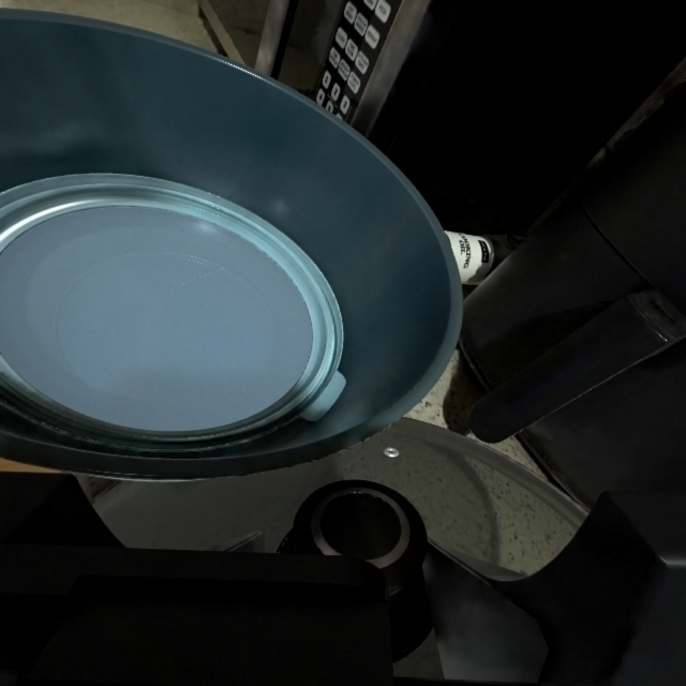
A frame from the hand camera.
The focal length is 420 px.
Depth of the blue bowl at [71, 120] from the viewer? around 26.5 centimetres
How far is the spot at pixel [487, 192] from where the picture was taken? around 45.0 centimetres
ok so the spot at pixel [561, 117] and the spot at pixel [301, 204], which one is further away from the camera in this shot the spot at pixel [561, 117]
